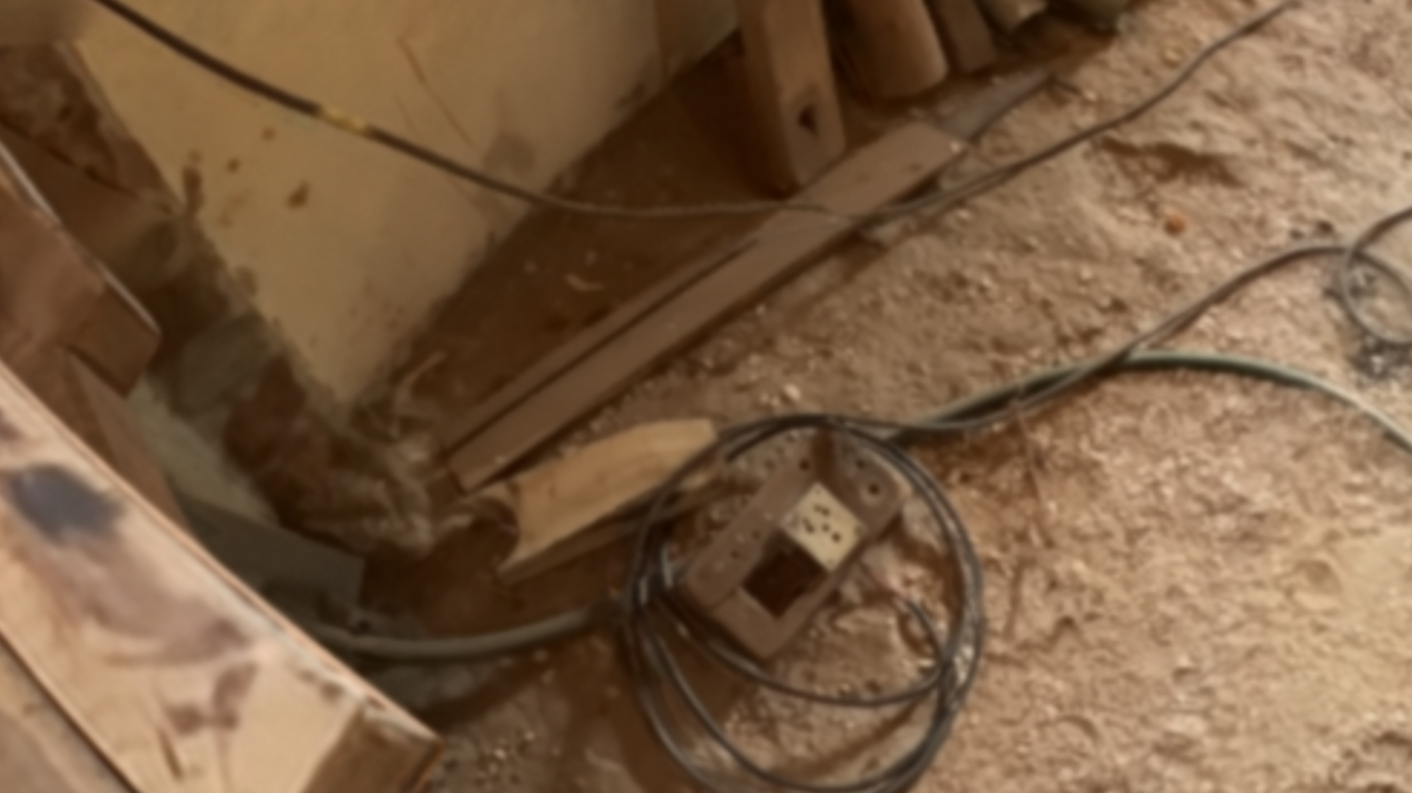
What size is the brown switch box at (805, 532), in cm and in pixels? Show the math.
Actual size ~ 27.5 cm
Edges: (716, 631), (873, 457)
Size in pixels = sqrt((873 - 716)**2 + (631 - 457)**2) = 234 px
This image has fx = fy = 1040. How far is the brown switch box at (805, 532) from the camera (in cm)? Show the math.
Distance from the camera = focal length * actual size / size in pixels = 1040 * 27.5 / 234 = 122.2 cm
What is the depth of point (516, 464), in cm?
124.1
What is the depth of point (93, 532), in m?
0.200
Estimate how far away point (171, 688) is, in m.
0.185
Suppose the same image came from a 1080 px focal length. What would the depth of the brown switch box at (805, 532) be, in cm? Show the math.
Distance from the camera = focal length * actual size / size in pixels = 1080 * 27.5 / 234 = 126.9 cm
